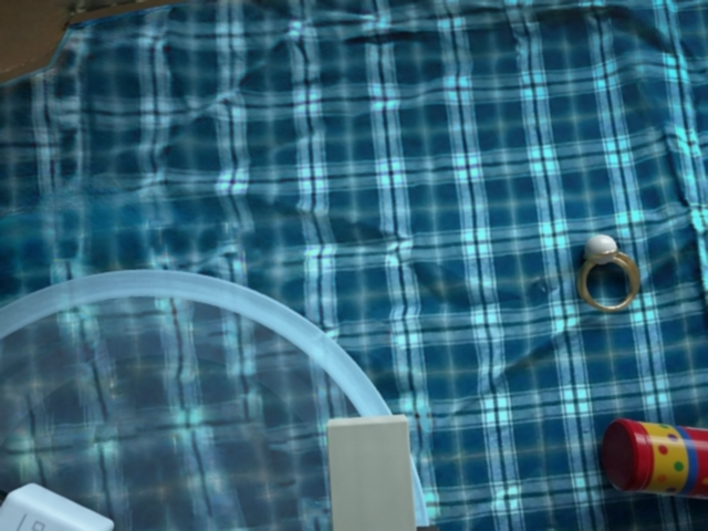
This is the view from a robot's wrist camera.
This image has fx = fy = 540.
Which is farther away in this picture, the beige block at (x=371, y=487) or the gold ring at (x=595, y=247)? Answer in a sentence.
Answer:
When the beige block at (x=371, y=487) and the gold ring at (x=595, y=247) are compared by camera distance, the farther is the gold ring.
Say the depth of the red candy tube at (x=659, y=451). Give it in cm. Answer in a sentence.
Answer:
The estimated depth of the red candy tube at (x=659, y=451) from the camera is 22.2 centimeters.
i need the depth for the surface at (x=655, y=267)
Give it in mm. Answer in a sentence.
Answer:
The surface at (x=655, y=267) sits 262 millimeters from the camera.
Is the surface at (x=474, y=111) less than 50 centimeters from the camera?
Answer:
Yes
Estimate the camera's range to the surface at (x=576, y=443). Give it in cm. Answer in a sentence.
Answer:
Measured from the camera, the surface at (x=576, y=443) is 25.1 centimeters away.
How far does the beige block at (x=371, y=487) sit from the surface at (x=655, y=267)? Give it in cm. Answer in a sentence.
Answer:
The 3D distance between the surface at (x=655, y=267) and the beige block at (x=371, y=487) comes to 17.8 centimeters.
